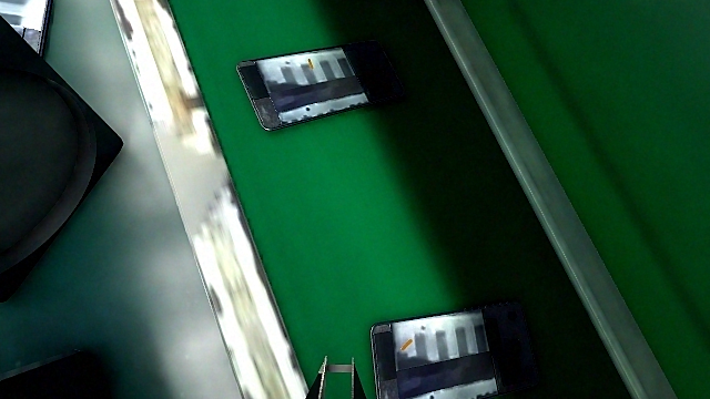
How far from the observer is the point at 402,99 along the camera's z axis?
323 millimetres

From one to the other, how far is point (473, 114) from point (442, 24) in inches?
4.96

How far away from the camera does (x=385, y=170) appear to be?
0.953 ft

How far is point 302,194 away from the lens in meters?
0.258

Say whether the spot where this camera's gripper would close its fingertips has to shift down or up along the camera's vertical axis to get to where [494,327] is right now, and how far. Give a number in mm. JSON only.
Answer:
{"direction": "down", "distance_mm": 47}

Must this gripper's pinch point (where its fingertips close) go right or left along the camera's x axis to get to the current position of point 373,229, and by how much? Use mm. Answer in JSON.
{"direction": "right", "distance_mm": 24}

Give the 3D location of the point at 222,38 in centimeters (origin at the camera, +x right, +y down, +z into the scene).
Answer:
(-12.8, -15.6, 27.7)

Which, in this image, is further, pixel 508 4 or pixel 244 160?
pixel 508 4

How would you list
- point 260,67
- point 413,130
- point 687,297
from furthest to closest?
1. point 687,297
2. point 413,130
3. point 260,67

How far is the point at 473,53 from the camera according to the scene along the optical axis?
367 millimetres

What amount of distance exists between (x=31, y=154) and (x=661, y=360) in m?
0.592

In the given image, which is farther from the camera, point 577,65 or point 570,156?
point 577,65

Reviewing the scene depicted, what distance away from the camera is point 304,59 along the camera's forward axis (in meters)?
0.294

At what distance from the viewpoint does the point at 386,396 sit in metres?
0.227

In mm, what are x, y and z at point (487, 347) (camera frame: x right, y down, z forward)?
(123, 137, 266)

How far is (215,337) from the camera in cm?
20.5

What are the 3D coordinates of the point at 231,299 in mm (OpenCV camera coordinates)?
(-91, 74, 211)

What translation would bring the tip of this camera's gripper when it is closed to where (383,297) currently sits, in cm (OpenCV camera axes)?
(3.2, 1.3, 12.1)

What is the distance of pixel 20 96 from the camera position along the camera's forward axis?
0.147 m

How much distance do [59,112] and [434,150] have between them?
0.987 ft

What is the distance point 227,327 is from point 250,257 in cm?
5.1

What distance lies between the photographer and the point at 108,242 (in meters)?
0.202

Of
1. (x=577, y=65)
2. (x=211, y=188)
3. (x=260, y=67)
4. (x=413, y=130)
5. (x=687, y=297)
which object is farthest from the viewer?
(x=577, y=65)

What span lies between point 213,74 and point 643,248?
1.771ft

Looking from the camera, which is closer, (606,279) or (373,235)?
(373,235)

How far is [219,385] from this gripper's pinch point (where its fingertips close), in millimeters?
121

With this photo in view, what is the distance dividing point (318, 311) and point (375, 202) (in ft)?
0.363
